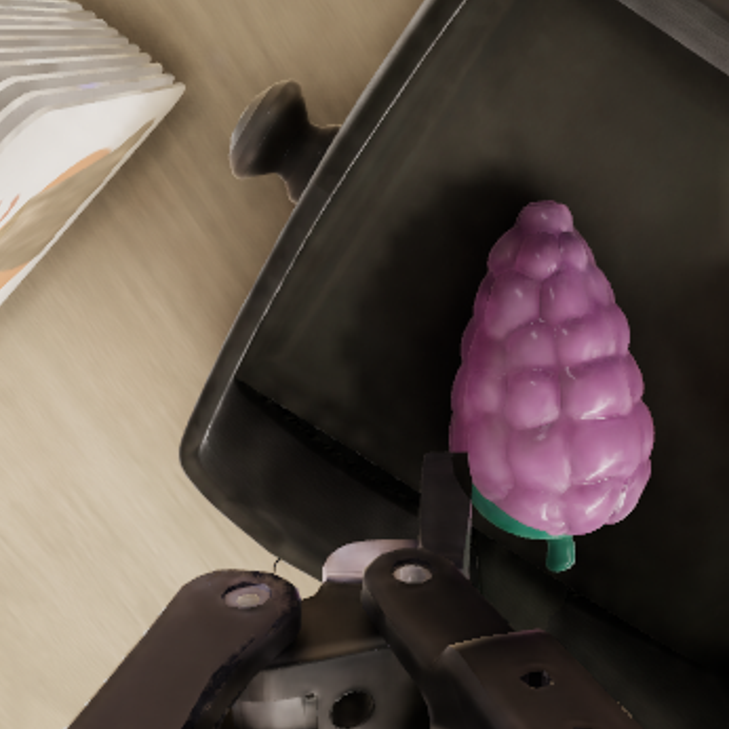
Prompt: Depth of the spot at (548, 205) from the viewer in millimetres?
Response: 237 millimeters.

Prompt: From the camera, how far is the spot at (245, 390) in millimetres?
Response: 269 millimeters.

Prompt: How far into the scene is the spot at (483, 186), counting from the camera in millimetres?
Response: 249 millimeters.

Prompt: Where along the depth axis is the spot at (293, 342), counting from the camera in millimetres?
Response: 263 millimeters.

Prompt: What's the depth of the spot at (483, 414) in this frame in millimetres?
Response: 234 millimeters.

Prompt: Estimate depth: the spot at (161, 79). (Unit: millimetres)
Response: 242 millimeters.

